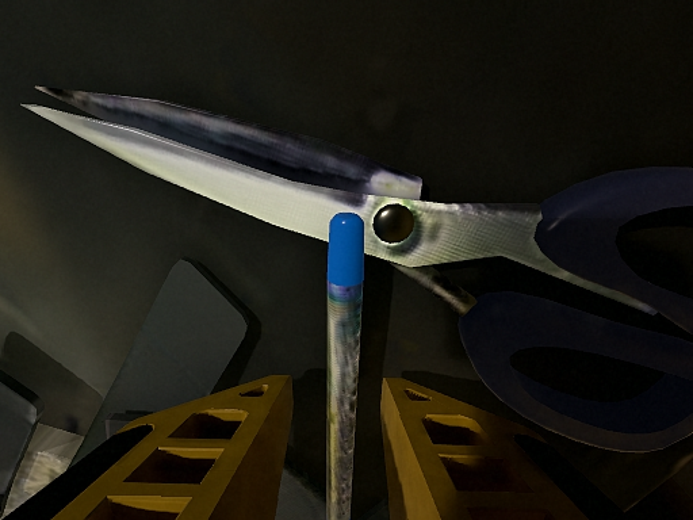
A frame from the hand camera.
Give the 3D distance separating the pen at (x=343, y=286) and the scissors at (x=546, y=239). 4.6 cm.
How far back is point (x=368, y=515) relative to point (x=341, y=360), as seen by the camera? 4.6 cm.
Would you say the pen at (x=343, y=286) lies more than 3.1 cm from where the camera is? Yes.
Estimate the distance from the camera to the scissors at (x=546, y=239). 7.1 cm.
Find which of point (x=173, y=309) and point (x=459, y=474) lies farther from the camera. Point (x=173, y=309).
